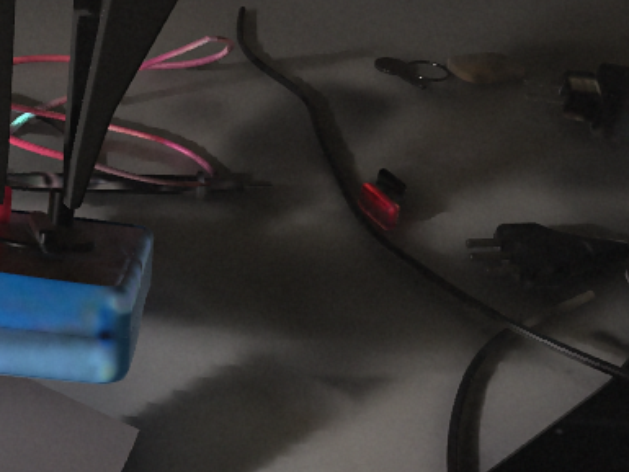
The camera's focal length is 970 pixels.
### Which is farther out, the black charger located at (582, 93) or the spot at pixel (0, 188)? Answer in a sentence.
The black charger located at (582, 93) lies farther out.

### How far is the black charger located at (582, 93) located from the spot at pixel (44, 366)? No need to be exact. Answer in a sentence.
My estimate is 37 centimeters.

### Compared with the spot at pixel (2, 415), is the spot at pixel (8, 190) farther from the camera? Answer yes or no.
Yes.

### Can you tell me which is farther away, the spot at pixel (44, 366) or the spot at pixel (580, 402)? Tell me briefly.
Looks like the spot at pixel (580, 402).

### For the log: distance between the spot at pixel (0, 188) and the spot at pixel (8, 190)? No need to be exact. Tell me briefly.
Just about 3 centimeters.

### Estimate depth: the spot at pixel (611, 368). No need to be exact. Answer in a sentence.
The camera is 35 centimeters from the spot at pixel (611, 368).

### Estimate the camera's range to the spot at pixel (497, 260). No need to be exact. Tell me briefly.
40 centimeters or so.

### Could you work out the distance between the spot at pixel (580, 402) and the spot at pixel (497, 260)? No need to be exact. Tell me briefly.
8 centimeters or so.

